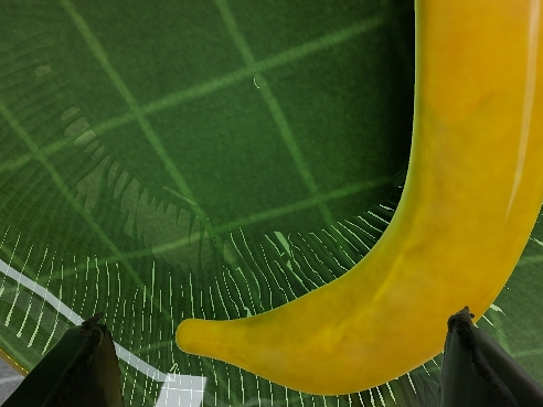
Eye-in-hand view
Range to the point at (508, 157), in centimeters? 12 centimeters.
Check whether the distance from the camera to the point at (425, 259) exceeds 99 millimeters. Yes.
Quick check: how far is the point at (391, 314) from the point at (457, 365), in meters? 0.07 meters.
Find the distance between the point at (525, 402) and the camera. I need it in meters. 0.07 meters.
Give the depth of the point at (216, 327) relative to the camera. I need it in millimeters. 197 millimeters.
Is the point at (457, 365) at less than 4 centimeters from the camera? No.
